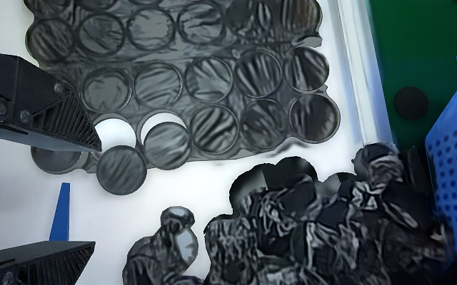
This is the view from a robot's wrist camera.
Let's figure out how wide the dark grey disc at [111, 174] is. [centimeters]
4.0
the depth at the dark grey disc at [111, 174], in centimeters?
28.3
How far is the dark grey sheet at [66, 45] from me, looking through this camera, in centimeters?
30.1
